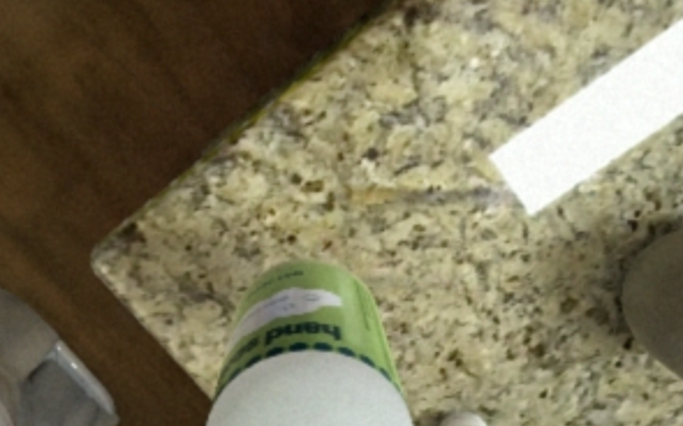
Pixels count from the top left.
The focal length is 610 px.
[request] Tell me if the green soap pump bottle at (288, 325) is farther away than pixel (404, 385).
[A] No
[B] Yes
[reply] [A]
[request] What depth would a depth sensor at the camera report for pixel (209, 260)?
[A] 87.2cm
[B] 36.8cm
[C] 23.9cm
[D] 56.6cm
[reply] [B]
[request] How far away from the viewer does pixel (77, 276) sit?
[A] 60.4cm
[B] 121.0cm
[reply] [B]
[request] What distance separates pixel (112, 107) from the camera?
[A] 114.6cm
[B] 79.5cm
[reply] [A]
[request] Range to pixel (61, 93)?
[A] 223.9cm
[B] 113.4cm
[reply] [B]
